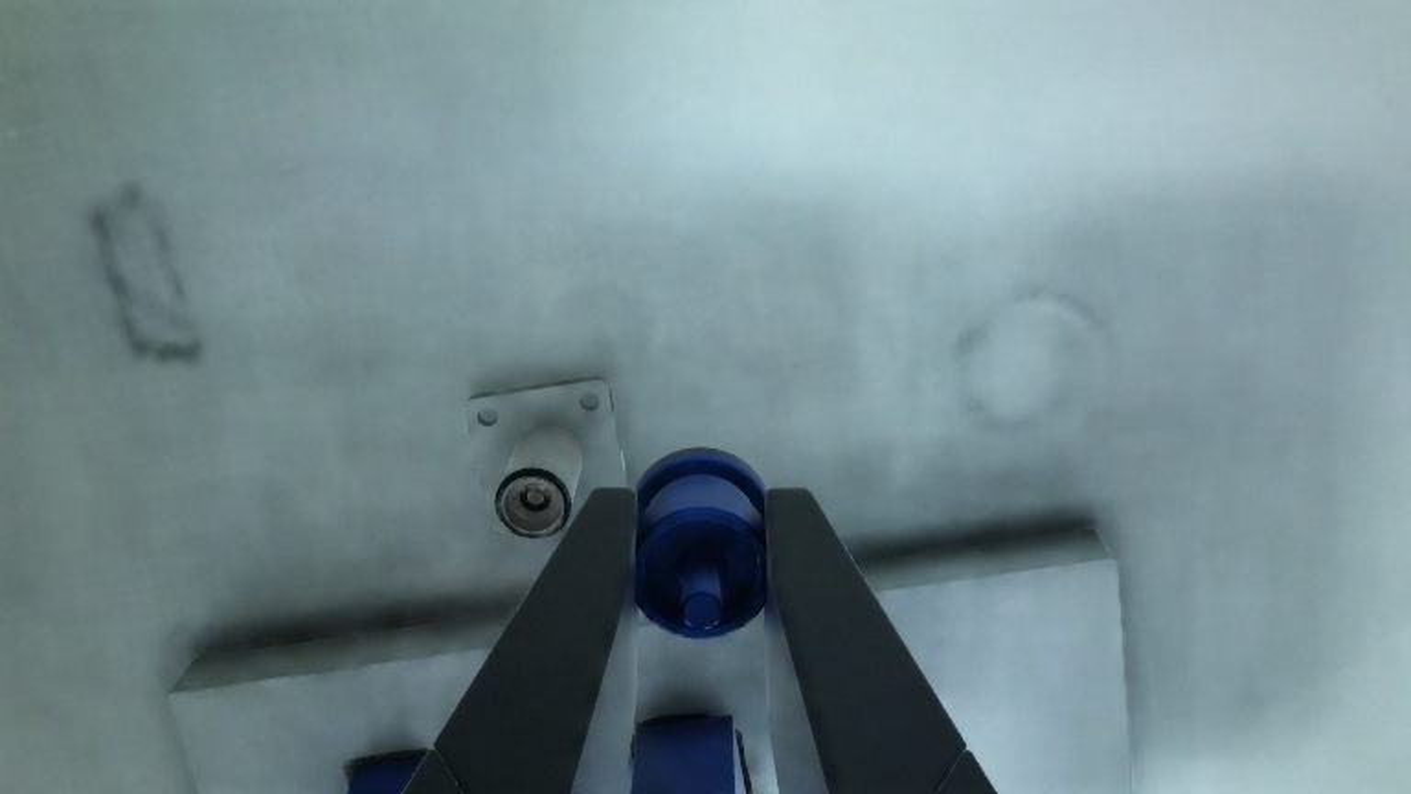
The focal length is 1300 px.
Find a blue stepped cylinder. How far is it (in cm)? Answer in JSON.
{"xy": [700, 565], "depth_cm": 11.7}
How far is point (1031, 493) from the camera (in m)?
0.161
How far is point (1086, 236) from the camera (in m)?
0.151
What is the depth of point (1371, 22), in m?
0.144
